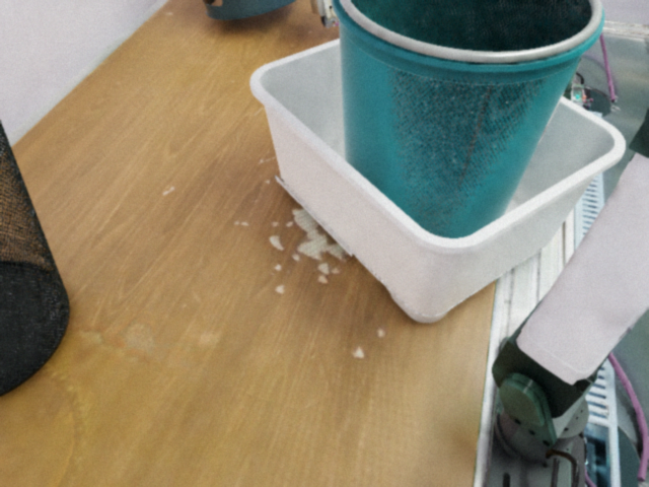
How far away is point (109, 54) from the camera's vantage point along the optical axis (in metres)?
0.998

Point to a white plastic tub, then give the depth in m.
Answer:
(309, 87), 0.711 m

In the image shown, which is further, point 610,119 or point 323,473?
point 610,119

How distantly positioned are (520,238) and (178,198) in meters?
0.438

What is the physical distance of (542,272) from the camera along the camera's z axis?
2.210 feet

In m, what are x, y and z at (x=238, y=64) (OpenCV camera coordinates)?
(-0.150, -0.313, 0.977)

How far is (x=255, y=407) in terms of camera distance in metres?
0.553

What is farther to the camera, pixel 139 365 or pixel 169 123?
pixel 169 123

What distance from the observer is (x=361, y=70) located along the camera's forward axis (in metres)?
0.503

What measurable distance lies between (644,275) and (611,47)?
884 mm

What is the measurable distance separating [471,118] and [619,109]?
56.4 centimetres

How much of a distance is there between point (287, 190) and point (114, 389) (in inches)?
12.74

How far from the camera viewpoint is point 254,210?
0.736 m

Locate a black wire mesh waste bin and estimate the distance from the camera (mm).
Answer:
[40, 333], 603 mm

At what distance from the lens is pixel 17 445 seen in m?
0.524

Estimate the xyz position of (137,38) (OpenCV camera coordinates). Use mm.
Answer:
(-347, -380, 1033)

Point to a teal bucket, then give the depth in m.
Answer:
(362, 123), 0.547 m

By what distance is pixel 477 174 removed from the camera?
21.14 inches

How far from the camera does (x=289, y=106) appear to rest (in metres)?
0.707

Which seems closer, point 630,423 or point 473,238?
point 473,238
